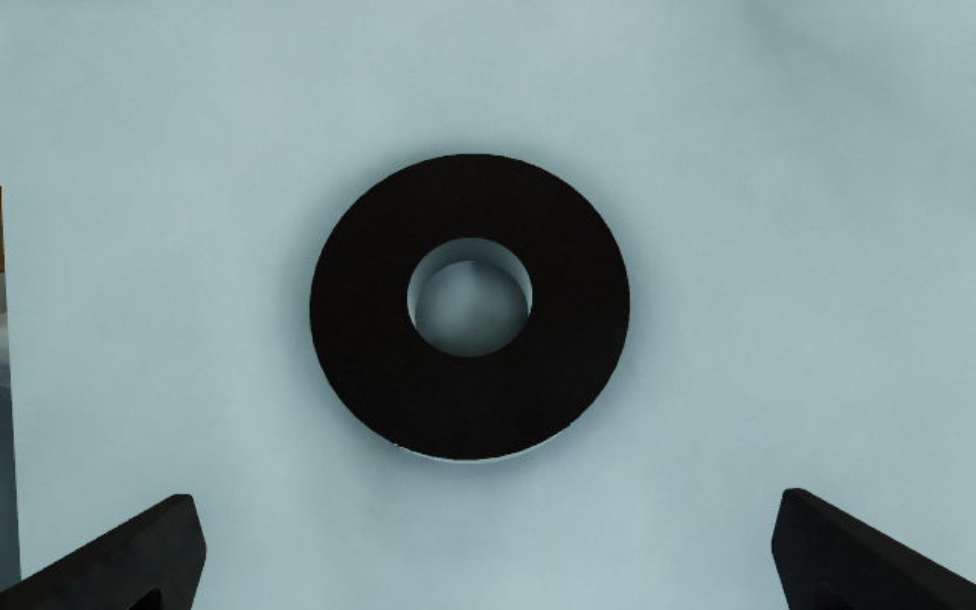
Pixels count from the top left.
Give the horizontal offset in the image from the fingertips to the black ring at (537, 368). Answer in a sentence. Measured sideways from the fingers, the position of the black ring is 1.2 cm right.
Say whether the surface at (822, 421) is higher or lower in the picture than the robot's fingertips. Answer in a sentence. In the picture, the surface at (822, 421) appears higher than the robot's fingertips.
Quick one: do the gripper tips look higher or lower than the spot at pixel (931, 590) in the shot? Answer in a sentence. The gripper tips are higher in the shot.
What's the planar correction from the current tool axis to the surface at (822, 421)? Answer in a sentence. The sideways and vertical offset from the gripper's axis to the surface at (822, 421) is 8.8 cm right and 2.0 cm down.
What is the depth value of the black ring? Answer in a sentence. The distance from the camera to the black ring is 15.5 cm.
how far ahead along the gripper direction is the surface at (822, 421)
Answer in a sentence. Along the gripper's pointing direction, the surface at (822, 421) lies ahead of the fingertips by 5.5 cm.
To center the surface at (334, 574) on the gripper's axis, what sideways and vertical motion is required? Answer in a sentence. The planar move that aligns the end effector with the surface at (334, 574) is 3.8 cm left and 4.8 cm down.
